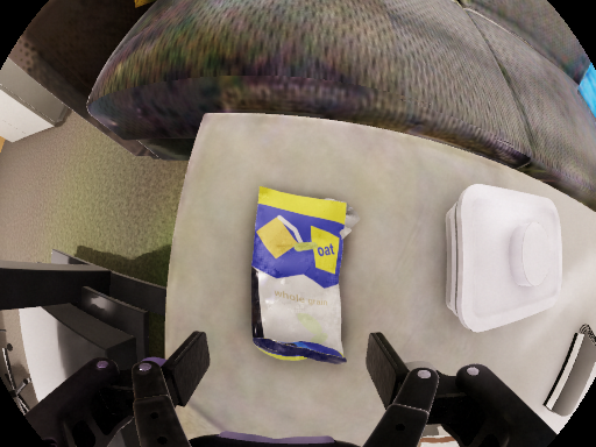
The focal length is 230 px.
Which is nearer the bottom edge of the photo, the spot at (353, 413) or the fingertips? The spot at (353, 413) is closer to the bottom edge than the fingertips.
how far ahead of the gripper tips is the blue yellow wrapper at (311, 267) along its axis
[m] 0.024 m in the pointing direction.
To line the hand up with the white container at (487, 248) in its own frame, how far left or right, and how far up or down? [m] It's 0.138 m right and 0.046 m up in the gripper's frame.
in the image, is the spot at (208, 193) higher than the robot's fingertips Yes.
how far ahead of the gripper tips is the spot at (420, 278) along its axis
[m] 0.039 m in the pointing direction.
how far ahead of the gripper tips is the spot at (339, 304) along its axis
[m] 0.027 m in the pointing direction.
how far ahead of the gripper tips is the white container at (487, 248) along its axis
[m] 0.008 m in the pointing direction.
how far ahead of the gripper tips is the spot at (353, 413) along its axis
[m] 0.019 m in the pointing direction.
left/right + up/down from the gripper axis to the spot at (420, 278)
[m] To line the gripper up with the spot at (420, 278) in its own frame, it should move 0.098 m right and 0.022 m up.
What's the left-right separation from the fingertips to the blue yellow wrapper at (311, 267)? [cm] About 1.4 cm right, I think.
